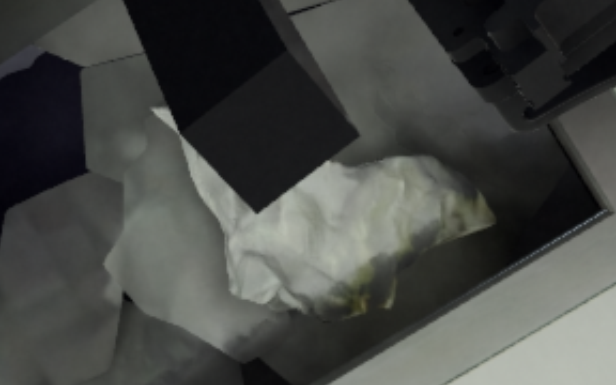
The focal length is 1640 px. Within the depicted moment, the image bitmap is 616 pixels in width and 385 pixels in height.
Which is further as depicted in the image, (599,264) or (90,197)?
(90,197)

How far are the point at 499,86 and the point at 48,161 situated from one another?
487 mm

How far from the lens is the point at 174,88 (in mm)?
311

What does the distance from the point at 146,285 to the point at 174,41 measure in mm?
303

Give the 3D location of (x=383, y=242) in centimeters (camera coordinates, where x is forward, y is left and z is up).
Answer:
(59.2, -2.7, -1.8)

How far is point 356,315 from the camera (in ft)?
2.03

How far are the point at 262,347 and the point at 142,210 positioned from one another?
0.225 ft

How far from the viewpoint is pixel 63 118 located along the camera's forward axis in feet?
2.61

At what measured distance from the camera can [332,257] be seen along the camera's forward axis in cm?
59.3

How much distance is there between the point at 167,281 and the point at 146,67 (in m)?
0.08

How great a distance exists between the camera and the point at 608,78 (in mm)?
348

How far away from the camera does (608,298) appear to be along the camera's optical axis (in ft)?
1.40

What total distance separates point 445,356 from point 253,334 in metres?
0.19

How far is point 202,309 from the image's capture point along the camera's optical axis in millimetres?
616

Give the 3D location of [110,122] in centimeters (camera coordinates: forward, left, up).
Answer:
(61.9, 7.5, 2.6)

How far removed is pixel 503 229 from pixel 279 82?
0.37 meters

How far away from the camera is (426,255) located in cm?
64.0

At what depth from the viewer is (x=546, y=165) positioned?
0.68 metres

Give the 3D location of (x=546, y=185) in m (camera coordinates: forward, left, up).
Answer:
(0.679, -0.098, 0.003)
